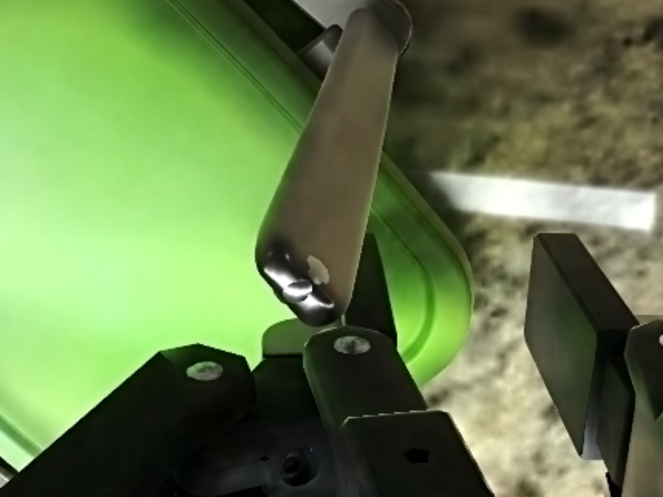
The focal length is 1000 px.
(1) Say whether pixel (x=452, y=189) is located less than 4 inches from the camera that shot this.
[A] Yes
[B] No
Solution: B
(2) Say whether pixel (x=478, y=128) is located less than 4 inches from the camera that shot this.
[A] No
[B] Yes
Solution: A
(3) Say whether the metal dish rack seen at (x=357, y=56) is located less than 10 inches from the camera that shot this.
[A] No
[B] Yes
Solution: B
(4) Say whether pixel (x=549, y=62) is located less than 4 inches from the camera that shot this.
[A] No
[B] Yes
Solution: A
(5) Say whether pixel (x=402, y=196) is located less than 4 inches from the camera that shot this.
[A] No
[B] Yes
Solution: A
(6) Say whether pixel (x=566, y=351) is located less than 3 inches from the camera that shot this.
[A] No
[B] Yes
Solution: A
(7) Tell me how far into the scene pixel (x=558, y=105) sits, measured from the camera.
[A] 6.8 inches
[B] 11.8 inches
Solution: A
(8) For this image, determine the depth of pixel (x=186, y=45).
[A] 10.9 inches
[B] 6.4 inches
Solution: B
